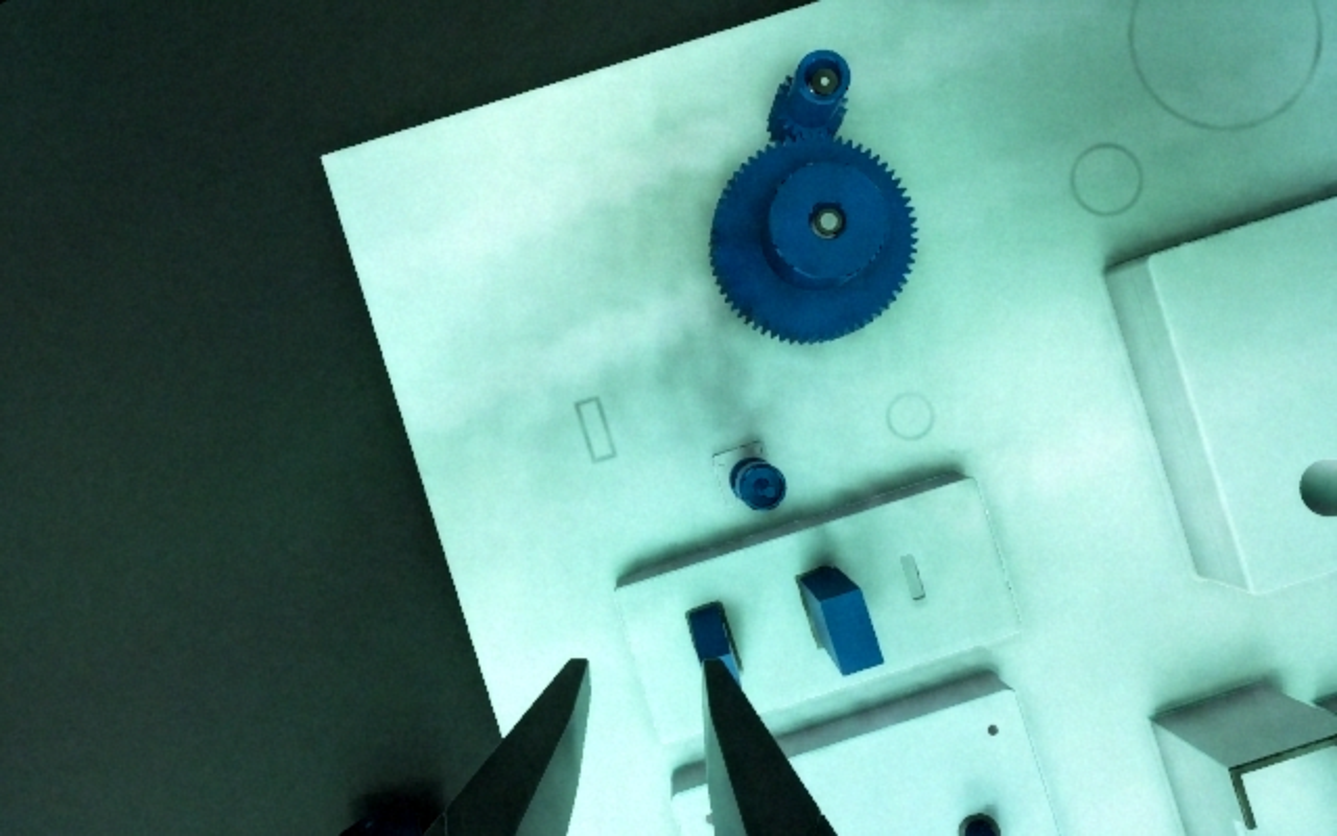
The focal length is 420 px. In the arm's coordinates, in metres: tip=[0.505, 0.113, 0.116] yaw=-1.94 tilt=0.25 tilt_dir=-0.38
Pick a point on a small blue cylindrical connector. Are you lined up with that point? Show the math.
Small blue cylindrical connector: pixel (757, 492)
Where the gripper would land: (652, 601)
Gap right in the image ≈ 0.029 m
Gap up in the image ≈ 0.037 m
Image right, in the arm's axes = (cos(yaw), sin(yaw)) = (cos(-1.94), sin(-1.94)) = (-0.361, -0.933)
Image up, in the arm's axes = (-sin(yaw), cos(yaw)) = (0.933, -0.361)
Move = gap right * image right + gap up * image up = 0.029 * (-0.361, -0.933) + 0.037 * (0.933, -0.361) = (0.024, -0.040) m
Target = tip + move = (0.505, 0.113) + (0.024, -0.040) = (0.529, 0.073) m
Distance to move = sqrt(0.024^2 + (-0.040)^2) = 0.047 m
Lined up (within 0.02 m)? 0.047 >= 0.02, so no
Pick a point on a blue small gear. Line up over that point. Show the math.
Blue small gear: pixel (822, 113)
Where the gripper would land: (652, 601)
Gap right in the image ≈ 0.050 m
Gap up in the image ≈ 0.144 m
Image right, in the arm's axes = (cos(yaw), sin(yaw)) = (cos(-1.94), sin(-1.94)) = (-0.361, -0.933)
Image up, in the arm's axes = (-sin(yaw), cos(yaw)) = (0.933, -0.361)
Move = gap right * image right + gap up * image up = 0.050 * (-0.361, -0.933) + 0.144 * (0.933, -0.361) = (0.116, -0.099) m
Target = tip + move = (0.505, 0.113) + (0.116, -0.099) = (0.621, 0.014) m
Distance to move = sqrt(0.116^2 + (-0.099)^2) = 0.153 m
Lined up before the move (within 0.02 m)? 0.153 >= 0.02, so no
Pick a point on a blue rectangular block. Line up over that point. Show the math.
Blue rectangular block: pixel (826, 607)
Where the gripper would land: (652, 601)
Gap right in the image ≈ 0.047 m
Gap up in the image ≈ 0.006 m
Image right, in the arm's axes = (cos(yaw), sin(yaw)) = (cos(-1.94), sin(-1.94)) = (-0.361, -0.933)
Image up, in the arm's axes = (-sin(yaw), cos(yaw)) = (0.933, -0.361)
Move = gap right * image right + gap up * image up = 0.047 * (-0.361, -0.933) + 0.006 * (0.933, -0.361) = (-0.011, -0.046) m
Target = tip + move = (0.505, 0.113) + (-0.011, -0.046) = (0.494, 0.067) m
Distance to move = sqrt((-0.011)^2 + (-0.046)^2) = 0.047 m
Lined up before the move (within 0.02 m)? 0.047 >= 0.02, so no
